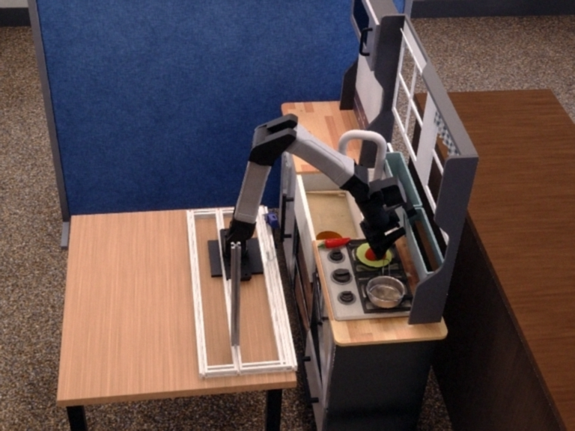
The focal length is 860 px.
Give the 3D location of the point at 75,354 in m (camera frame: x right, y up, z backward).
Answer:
(-0.509, -0.334, -2.064)

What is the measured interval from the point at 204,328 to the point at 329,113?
1.06m

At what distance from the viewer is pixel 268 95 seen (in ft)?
9.74

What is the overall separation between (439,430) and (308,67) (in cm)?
126.0

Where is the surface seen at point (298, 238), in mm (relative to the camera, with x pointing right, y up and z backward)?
(36, -76, -2841)

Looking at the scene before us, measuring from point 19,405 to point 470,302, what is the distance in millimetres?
1370

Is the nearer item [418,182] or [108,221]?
[108,221]

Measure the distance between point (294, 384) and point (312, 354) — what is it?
1.697 ft

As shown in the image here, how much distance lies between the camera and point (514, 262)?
7.108ft

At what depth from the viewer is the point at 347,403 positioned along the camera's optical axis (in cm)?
236.4

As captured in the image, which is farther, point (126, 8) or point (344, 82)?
point (344, 82)

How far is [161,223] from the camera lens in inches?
96.33

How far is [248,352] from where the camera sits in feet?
6.86

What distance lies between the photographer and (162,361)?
81.12 inches

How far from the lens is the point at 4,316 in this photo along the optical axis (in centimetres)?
285.7

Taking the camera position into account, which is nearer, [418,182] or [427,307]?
[427,307]

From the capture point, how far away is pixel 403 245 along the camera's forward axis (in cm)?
241.7

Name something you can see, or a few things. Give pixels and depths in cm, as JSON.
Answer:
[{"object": "faucet", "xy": [344, 139], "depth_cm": 242.0}, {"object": "oven door", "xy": [308, 364], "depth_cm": 263.8}, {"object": "microwave door", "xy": [360, 10], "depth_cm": 258.1}]
